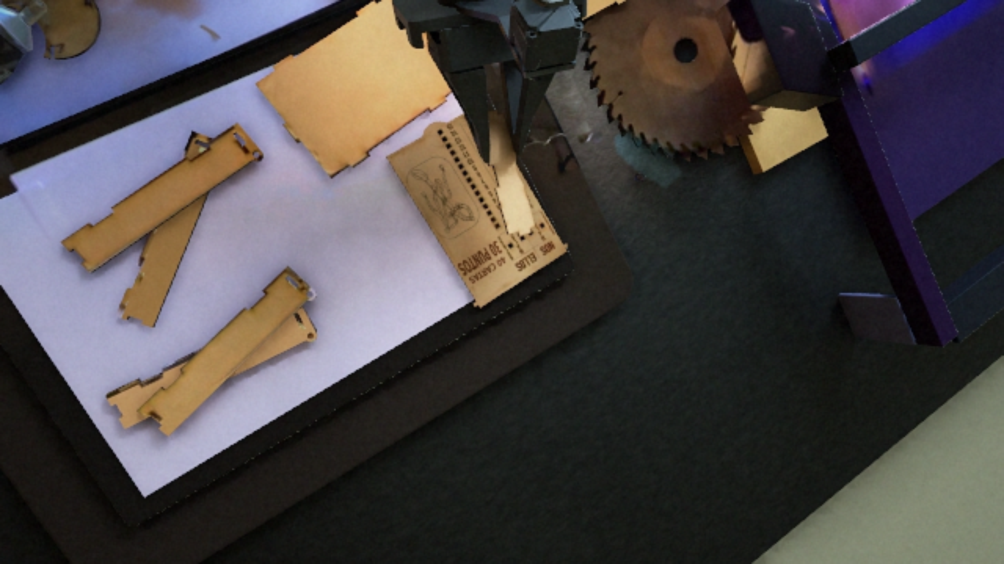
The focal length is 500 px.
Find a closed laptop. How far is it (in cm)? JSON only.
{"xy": [146, 506], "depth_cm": 34.0}
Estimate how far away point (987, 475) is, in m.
0.49
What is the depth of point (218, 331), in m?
0.35
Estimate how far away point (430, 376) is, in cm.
39.5
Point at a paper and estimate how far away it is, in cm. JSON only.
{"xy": [358, 221], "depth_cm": 36.8}
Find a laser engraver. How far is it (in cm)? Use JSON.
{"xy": [805, 55], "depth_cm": 38.2}
